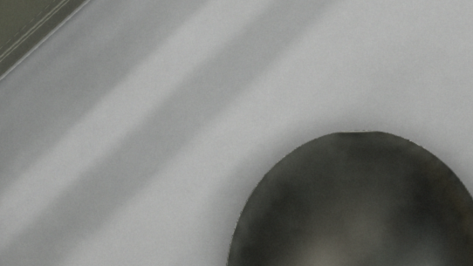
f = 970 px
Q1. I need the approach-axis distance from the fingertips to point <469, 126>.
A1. 6.2 cm

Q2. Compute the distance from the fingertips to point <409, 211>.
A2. 5.2 cm

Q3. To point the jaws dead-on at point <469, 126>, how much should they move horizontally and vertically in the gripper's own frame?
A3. 3.0 cm right and 1.6 cm down

